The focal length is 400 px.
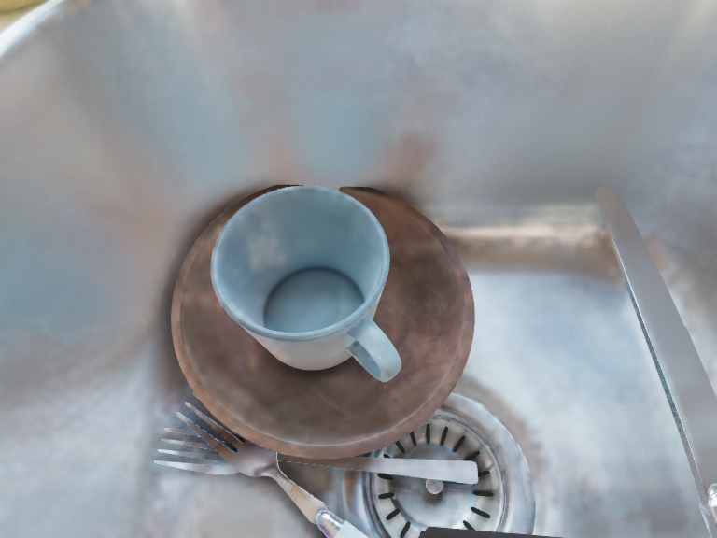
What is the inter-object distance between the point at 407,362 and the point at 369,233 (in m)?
0.093

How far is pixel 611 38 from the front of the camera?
19.9 centimetres

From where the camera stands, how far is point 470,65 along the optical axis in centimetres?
21.3

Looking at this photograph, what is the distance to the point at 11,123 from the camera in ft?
0.499

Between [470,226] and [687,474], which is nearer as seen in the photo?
[687,474]

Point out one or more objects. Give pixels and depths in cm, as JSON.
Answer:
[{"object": "steel utensil", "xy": [420, 468], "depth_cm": 24.7}, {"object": "knife", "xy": [666, 318], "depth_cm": 14.9}, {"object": "white handled fork", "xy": [259, 462], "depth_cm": 23.4}, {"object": "grey blue mug", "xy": [301, 294], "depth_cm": 28.0}]

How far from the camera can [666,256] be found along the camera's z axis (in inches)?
10.74

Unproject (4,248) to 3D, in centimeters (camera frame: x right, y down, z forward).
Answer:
(-13.3, -0.8, 14.9)

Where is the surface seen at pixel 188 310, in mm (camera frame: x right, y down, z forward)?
(-108, 26, 252)

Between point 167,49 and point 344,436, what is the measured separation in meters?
0.224

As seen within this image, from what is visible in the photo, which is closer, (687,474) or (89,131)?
(89,131)

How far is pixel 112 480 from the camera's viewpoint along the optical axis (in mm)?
203

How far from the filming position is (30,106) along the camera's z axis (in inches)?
6.29

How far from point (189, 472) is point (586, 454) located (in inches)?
9.25

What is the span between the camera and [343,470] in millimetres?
246

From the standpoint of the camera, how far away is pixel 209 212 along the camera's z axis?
28.1 centimetres

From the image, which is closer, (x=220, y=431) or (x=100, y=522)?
(x=100, y=522)

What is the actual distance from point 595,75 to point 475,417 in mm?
211
